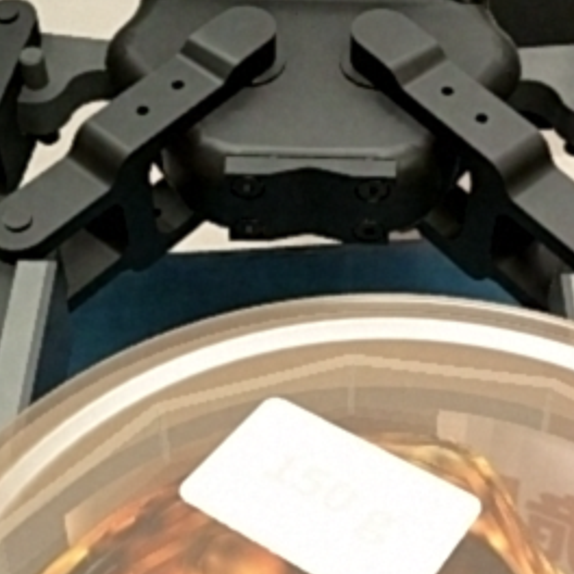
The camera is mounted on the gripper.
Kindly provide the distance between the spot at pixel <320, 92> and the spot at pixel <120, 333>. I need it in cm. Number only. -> 15.1
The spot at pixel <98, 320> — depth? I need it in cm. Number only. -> 36.2
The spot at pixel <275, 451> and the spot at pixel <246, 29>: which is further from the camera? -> spot at pixel <246, 29>
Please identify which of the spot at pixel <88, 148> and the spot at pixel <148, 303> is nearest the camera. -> spot at pixel <88, 148>
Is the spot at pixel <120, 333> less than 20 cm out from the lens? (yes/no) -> No
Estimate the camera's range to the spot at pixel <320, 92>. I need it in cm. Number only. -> 22.7
